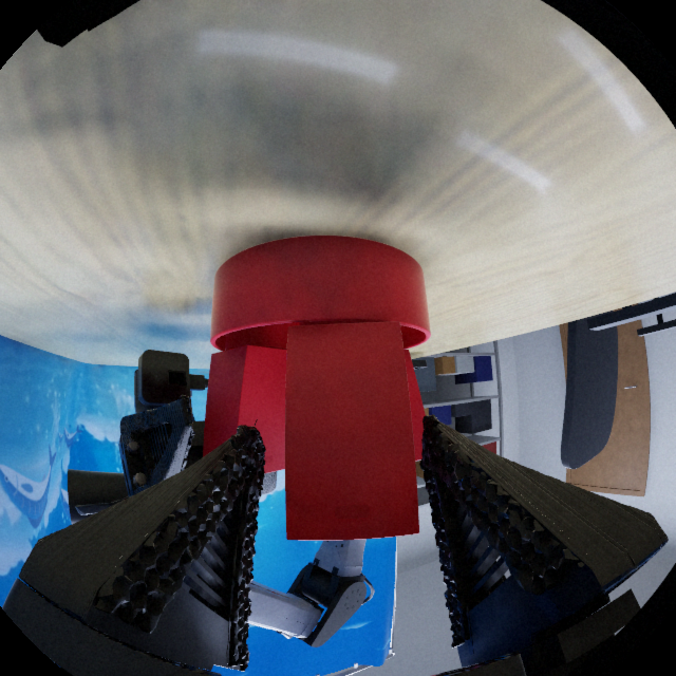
**Question:** Before I do anything, I need to know how wide the red leg at pixel (x=361, y=462) is. [inches] Leave out the unit.
**Answer:** 1.4

**Question:** Camera distance of the red leg at pixel (x=361, y=462)? [inches] Leave out the unit.
**Answer:** 2.9

